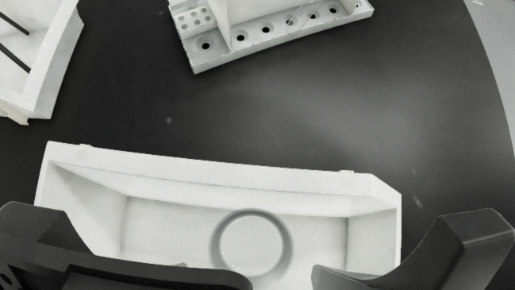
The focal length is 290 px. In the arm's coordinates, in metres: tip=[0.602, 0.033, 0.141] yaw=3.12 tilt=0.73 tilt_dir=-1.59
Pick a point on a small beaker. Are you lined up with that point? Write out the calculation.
Small beaker: at (244, 234)
Going straight down, the gripper lands at: (250, 260)
Error right in the image ~ -0.004 m
Error up in the image ~ 0.020 m
Image right, in the arm's axes = (cos(yaw), sin(yaw)) = (cos(3.12), sin(3.12)) = (-1.000, 0.022)
Image up, in the arm's axes = (-sin(yaw), cos(yaw)) = (-0.022, -1.000)
Move = error right * image right + error up * image up = -0.004 * (-1.000, 0.022) + 0.020 * (-0.022, -1.000) = (0.004, -0.020) m
Target = tip + move = (0.602, 0.033) + (0.004, -0.020) = (0.606, 0.013) m
Length of the move = sqrt(0.004**2 + (-0.020)**2) = 0.02040 m
Lined up (within 0.02 m)? 0.02040 >= 0.02, so no
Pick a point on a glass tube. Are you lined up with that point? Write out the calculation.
Glass tube: at (297, 23)
Going straight down, the gripper lands at: (250, 260)
Error right in the image ~ 0.042 m
Error up in the image ~ 0.208 m
Image right, in the arm's axes = (cos(yaw), sin(yaw)) = (cos(3.12), sin(3.12)) = (-1.000, 0.022)
Image up, in the arm's axes = (-sin(yaw), cos(yaw)) = (-0.022, -1.000)
Move = error right * image right + error up * image up = 0.042 * (-1.000, 0.022) + 0.208 * (-0.022, -1.000) = (-0.047, -0.207) m
Target = tip + move = (0.602, 0.033) + (-0.047, -0.207) = (0.555, -0.174) m
Length of the move = sqrt((-0.047)**2 + (-0.207)**2) = 0.212 m
Lined up (within 0.02 m)? 0.212 >= 0.02, so no
